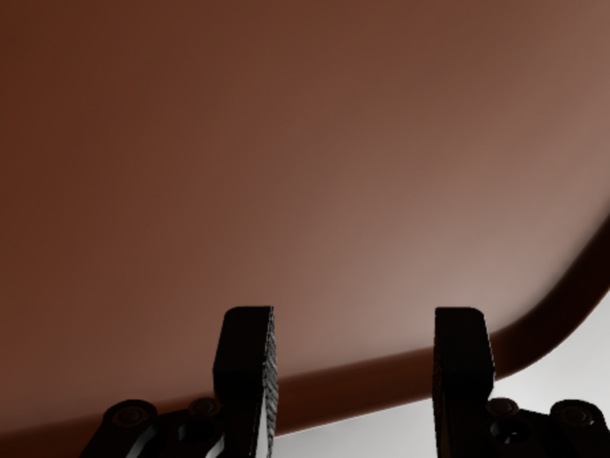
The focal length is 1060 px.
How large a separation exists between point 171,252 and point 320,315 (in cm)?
7.3

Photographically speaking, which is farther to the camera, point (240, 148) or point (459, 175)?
point (459, 175)

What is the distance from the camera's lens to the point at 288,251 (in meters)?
0.285

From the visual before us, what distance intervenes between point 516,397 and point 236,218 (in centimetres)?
25.1

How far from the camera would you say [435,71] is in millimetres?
261

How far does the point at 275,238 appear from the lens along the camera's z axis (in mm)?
277

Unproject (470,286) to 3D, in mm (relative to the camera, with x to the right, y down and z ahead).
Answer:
(56, 19, 358)

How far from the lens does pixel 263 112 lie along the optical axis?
0.239 m

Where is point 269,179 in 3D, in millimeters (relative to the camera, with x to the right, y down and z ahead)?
(-8, -12, 258)

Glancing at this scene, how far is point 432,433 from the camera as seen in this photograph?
17.72 inches

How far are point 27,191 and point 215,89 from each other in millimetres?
44

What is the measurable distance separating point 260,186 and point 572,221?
14.7 cm

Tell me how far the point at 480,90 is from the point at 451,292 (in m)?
0.096

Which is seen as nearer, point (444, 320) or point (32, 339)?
point (444, 320)

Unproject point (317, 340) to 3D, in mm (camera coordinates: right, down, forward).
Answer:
(4, 35, 330)

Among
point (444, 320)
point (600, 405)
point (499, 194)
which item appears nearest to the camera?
point (444, 320)

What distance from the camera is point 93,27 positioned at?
7.81 inches

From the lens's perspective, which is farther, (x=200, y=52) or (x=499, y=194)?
(x=499, y=194)

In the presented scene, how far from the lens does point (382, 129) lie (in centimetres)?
26.7

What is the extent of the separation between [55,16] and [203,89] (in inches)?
1.60

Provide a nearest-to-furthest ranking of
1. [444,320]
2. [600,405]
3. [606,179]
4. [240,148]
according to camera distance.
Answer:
[444,320], [240,148], [606,179], [600,405]

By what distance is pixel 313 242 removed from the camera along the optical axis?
0.288 metres

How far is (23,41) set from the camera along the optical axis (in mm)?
193
